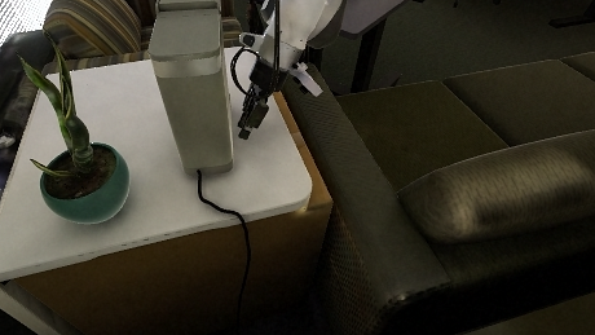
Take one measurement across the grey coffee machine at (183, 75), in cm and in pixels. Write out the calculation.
Real size ≈ 11.1 cm
Edges: (156, 78), (226, 72)
Size in the image = √((226 − 156)² + (78 − 72)²) = 70 px
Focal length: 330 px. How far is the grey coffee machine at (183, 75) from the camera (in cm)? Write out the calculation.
Depth = focal length × real size ÷ size in the image = 330 × 11.1 ÷ 70 = 52.3 cm
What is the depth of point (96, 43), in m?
1.128
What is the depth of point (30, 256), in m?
0.577
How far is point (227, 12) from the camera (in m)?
1.762
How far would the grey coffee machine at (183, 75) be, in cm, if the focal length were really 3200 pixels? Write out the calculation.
Depth = focal length × real size ÷ size in the image = 3200 × 11.1 ÷ 70 = 507.4 cm
